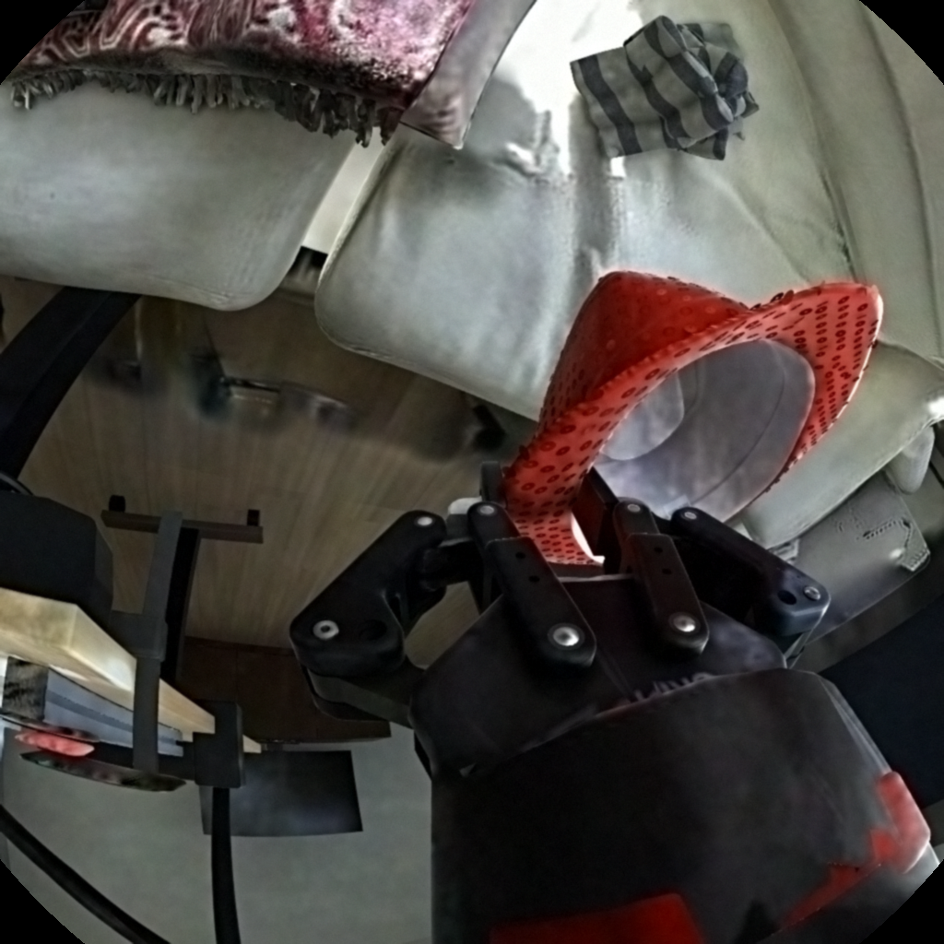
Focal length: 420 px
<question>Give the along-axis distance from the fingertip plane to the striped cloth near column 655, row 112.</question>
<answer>0.174 meters.</answer>
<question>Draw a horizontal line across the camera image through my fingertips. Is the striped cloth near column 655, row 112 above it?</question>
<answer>Yes.</answer>
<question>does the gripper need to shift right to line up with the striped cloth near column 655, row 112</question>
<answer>Yes.</answer>
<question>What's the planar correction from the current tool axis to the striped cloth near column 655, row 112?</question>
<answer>Right: 0.134 meters; up: 0.250 meters.</answer>
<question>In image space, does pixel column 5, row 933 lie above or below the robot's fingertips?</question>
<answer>Below.</answer>
